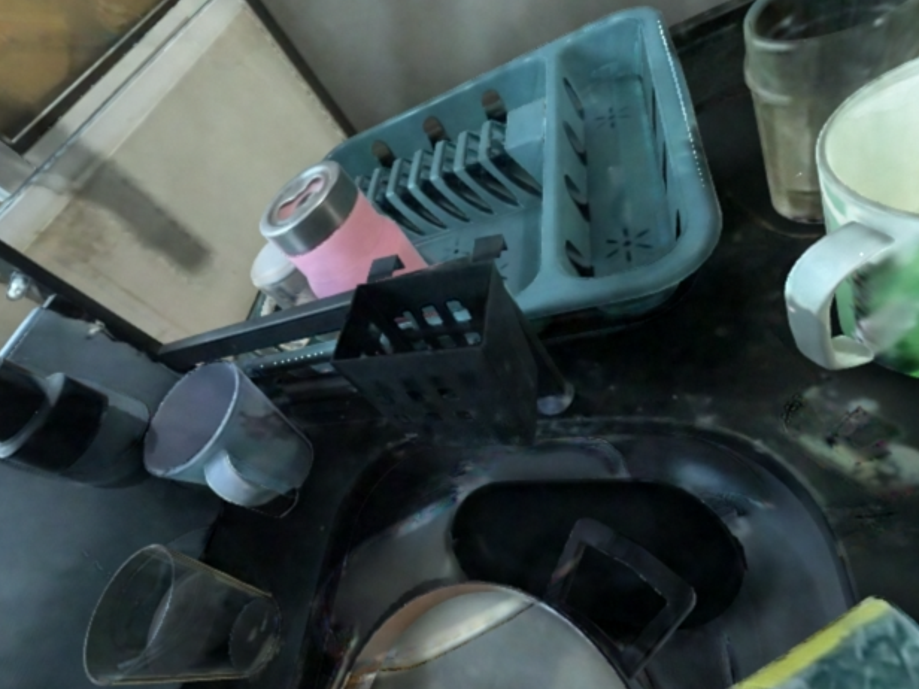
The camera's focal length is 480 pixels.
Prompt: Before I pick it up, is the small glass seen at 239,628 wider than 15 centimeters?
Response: No

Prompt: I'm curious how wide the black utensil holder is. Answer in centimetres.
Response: 9.2 centimeters

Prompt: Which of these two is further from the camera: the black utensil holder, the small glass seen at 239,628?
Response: The small glass

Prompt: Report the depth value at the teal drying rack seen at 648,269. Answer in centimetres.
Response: 25.5 centimeters

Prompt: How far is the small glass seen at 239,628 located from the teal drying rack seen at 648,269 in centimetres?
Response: 31.2 centimeters

